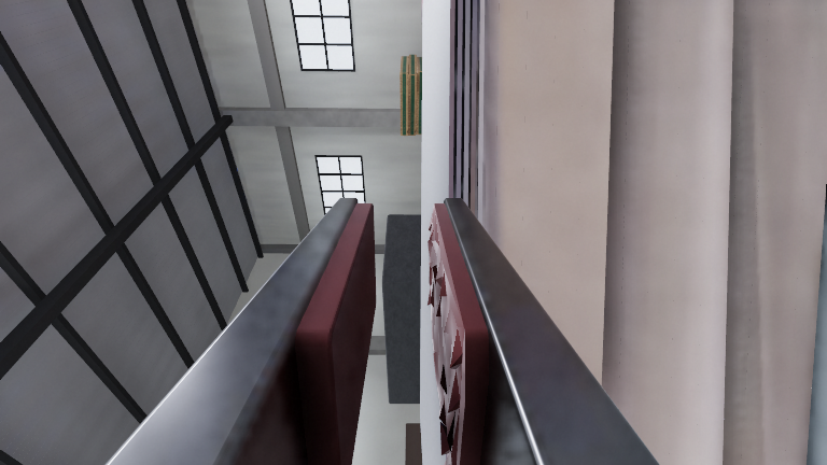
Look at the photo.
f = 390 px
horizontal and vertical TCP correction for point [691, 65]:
0.085 m to the right, then 0.038 m up
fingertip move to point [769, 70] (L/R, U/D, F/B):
0.110 m to the right, then 0.036 m up, then 0.055 m forward
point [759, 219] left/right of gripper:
Right
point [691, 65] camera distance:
0.114 m
